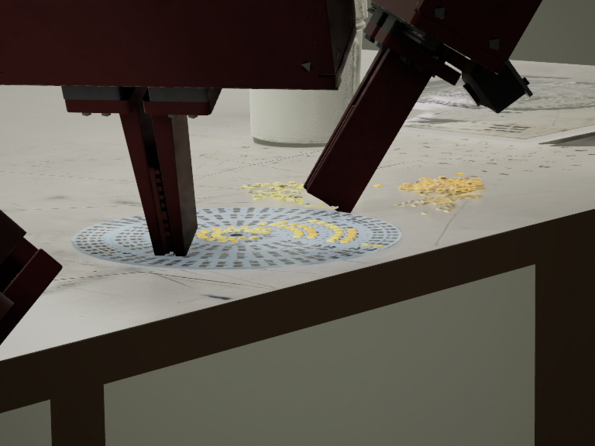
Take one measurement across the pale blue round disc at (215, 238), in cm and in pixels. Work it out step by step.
Real size: about 14.0 cm
Opposite edges: (71, 238), (402, 238)
Size in pixels = 402 - 71 = 331 px
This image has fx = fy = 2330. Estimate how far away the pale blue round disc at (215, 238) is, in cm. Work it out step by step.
Distance from the camera = focal length * real size / size in pixels = 2330 * 14.0 / 331 = 98.5 cm
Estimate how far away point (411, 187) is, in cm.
111.6
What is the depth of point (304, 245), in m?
0.966
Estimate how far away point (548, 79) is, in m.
1.531
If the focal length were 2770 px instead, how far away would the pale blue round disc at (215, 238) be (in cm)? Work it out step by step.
Distance from the camera = focal length * real size / size in pixels = 2770 * 14.0 / 331 = 117.2 cm
